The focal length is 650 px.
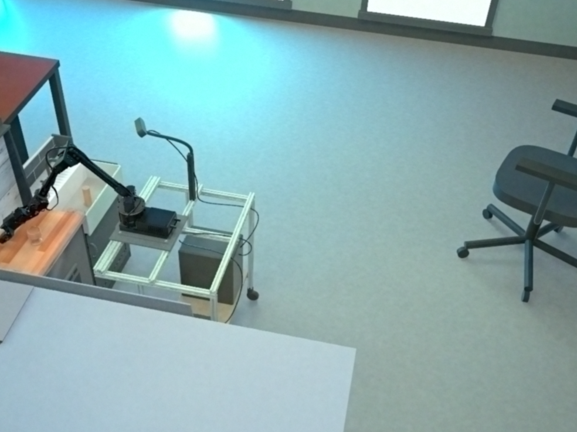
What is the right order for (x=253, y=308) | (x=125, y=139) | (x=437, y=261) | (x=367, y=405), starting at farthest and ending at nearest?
(x=125, y=139)
(x=437, y=261)
(x=253, y=308)
(x=367, y=405)

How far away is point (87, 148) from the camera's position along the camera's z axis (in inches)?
147.22

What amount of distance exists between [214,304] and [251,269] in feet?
2.039

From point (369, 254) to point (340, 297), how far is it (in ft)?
1.075

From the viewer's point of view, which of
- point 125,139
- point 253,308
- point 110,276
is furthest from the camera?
point 125,139

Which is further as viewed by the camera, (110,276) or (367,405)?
(367,405)

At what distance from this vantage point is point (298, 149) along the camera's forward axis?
151.07 inches

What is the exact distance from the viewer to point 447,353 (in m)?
2.728

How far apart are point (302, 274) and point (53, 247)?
45.99 inches

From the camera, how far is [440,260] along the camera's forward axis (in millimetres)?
3165

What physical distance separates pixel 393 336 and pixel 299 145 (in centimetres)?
149.1

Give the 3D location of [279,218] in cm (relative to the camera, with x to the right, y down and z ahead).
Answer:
(-4.7, 1.4, 334.5)

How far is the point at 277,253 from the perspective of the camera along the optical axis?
3.146 metres

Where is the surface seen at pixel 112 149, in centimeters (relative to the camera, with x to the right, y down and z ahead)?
(-101.6, -38.4, 374.3)

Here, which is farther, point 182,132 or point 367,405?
point 182,132

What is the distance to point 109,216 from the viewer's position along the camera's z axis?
2.751 meters

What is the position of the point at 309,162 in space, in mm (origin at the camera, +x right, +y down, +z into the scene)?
(124, -310, 3742)

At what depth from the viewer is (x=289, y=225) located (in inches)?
130.18

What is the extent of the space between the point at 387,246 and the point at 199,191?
1.126 metres

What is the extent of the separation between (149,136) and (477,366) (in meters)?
2.283

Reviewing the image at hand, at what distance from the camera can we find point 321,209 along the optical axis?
3417 mm

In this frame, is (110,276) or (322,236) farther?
(322,236)

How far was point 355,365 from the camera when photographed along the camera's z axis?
2656 mm
